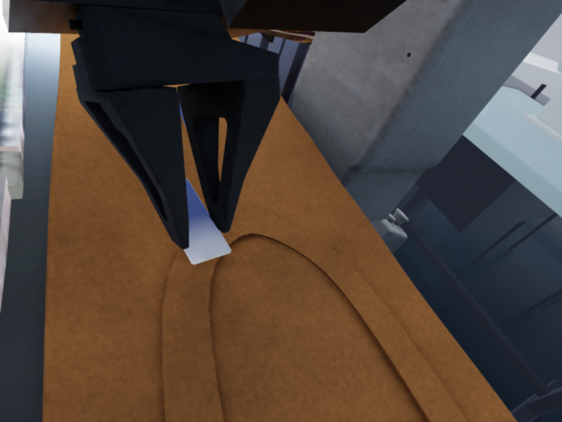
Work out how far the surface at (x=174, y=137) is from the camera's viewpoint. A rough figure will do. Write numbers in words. twelve centimetres
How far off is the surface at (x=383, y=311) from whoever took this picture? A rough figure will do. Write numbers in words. twenty-two centimetres
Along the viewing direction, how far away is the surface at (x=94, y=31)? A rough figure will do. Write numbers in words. nine centimetres
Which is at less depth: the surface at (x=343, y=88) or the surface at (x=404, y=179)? the surface at (x=343, y=88)
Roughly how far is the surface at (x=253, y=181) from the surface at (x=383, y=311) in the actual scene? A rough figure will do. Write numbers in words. fourteen centimetres
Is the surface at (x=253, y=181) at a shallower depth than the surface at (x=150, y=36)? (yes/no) no
